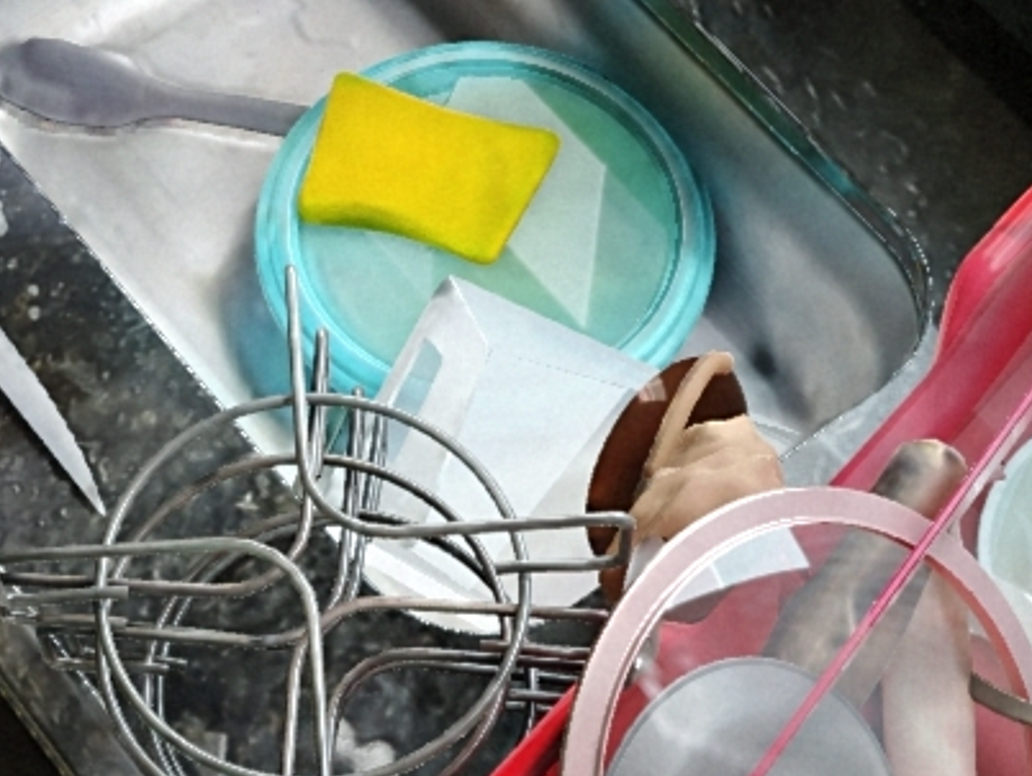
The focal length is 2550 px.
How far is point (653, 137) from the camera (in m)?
1.225
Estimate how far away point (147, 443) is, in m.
1.080
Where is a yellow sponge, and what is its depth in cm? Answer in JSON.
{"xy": [401, 145], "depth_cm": 121.6}
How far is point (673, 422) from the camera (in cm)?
101.5
